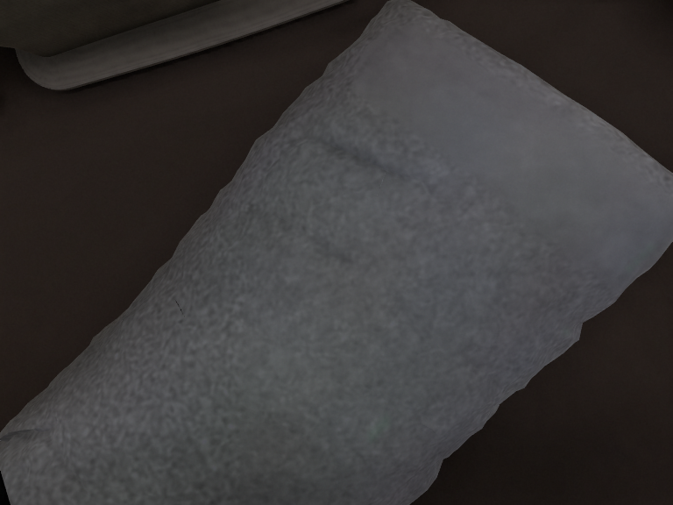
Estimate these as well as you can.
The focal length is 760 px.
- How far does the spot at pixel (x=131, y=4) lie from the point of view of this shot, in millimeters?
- 212 mm
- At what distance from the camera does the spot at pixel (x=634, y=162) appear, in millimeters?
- 139 mm
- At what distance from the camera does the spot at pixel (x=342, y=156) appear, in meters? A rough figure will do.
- 0.15 m
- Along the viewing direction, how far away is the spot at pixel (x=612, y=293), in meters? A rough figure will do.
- 0.15 m
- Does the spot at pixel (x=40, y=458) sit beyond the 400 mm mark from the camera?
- no
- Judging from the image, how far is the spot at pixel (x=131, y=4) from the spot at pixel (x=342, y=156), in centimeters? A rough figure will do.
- 10 cm
